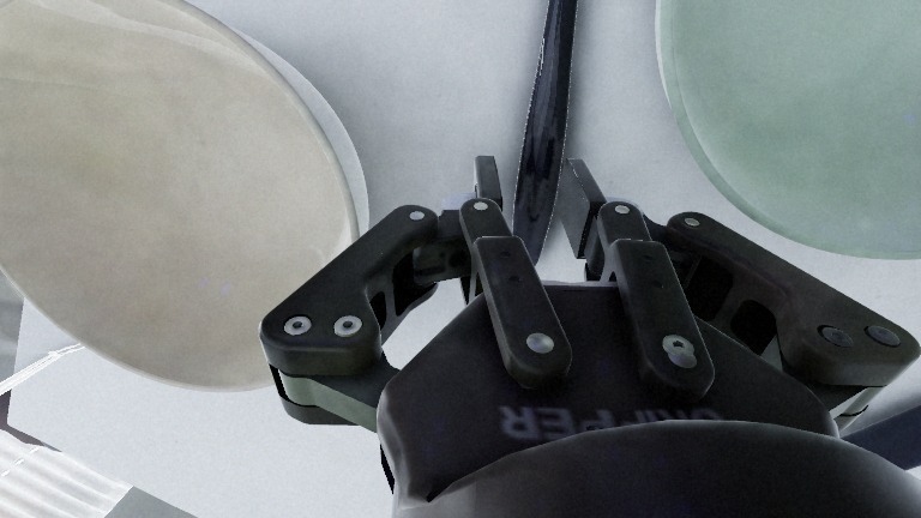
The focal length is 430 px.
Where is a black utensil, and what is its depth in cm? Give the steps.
Position in the image: (536, 186)
Endpoints: (525, 128), (565, 134)
Size in pixels = sqrt((565 - 525)^2 + (134 - 128)^2) = 40 px
Physical size: about 1.7 cm
Depth = focal length * physical size / size in pixels = 430 * 1.7 / 40 = 18.3 cm
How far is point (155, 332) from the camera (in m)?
0.194
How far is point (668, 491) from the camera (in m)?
0.038
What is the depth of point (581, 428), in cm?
7.1
